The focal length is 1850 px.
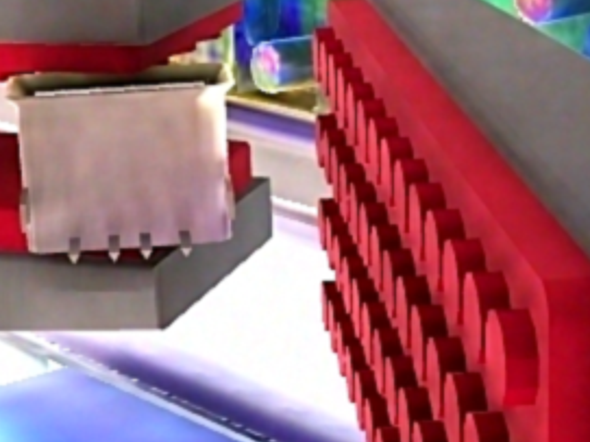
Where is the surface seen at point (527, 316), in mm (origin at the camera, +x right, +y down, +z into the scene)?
(7, 3, 58)

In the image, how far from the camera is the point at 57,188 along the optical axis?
0.12m

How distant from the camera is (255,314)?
0.26 m

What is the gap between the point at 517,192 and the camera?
0.07m

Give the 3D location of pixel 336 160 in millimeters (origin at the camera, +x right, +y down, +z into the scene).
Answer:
(2, -3, 100)

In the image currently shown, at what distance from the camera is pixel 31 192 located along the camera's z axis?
116 millimetres

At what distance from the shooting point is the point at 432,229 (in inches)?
2.74

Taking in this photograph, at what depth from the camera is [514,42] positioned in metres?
0.09

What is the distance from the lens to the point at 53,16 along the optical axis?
11.8 centimetres

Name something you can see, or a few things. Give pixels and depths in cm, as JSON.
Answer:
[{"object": "silver metal component", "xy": [85, 129], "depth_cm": 11.5}]

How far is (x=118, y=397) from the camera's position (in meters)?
0.28
